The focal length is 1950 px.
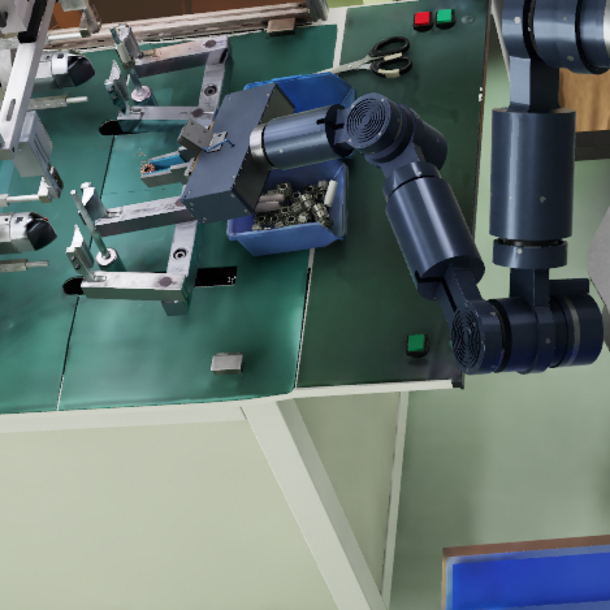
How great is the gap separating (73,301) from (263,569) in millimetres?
463

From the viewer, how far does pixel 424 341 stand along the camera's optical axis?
2217mm

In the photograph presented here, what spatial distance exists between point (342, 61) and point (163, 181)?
1.386 ft

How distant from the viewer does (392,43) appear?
2.539 m

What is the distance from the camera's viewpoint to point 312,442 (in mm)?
2402

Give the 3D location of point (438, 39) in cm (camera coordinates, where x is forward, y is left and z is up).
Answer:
(252.3, -17.3, 34.3)

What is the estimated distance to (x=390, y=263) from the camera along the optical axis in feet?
7.590

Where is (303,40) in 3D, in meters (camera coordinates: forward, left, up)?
(2.586, 0.002, 0.350)

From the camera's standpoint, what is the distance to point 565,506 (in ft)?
9.493

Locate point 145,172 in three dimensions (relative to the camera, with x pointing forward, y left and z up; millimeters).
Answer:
(2238, 184, 152)

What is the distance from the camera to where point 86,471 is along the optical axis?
2439mm

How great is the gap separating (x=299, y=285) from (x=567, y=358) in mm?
476

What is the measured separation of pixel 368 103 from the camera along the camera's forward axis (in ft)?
6.740

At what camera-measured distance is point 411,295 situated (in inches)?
89.57

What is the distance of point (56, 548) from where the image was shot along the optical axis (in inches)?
102.56
